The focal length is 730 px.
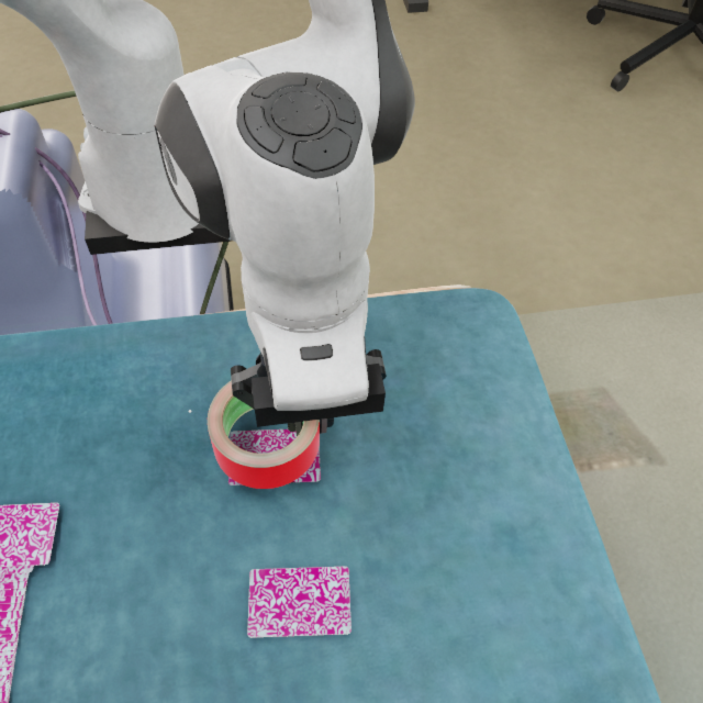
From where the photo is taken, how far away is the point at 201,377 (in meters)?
0.763

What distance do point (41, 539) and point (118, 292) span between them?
2.184ft

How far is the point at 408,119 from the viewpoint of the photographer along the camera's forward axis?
50.6cm

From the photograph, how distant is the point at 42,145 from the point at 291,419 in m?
0.680

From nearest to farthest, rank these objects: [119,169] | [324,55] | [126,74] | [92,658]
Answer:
[324,55] → [92,658] → [126,74] → [119,169]

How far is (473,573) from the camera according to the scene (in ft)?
2.143

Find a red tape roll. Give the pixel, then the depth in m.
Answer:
(256,470), 0.633 m

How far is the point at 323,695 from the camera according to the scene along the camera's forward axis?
59.3 centimetres

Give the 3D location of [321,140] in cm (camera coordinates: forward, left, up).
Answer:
(38.9, 1.6, 11.3)

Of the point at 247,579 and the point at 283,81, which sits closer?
the point at 283,81

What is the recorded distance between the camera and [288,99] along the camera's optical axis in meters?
0.399

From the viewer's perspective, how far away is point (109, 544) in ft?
2.163

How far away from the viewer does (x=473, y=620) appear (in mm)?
630

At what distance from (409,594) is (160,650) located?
21.5 cm

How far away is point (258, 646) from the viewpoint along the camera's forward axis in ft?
2.011

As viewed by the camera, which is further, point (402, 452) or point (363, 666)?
point (402, 452)

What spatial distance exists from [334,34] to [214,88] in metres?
0.095

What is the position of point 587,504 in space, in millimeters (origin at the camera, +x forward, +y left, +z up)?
(695, -224, -146)
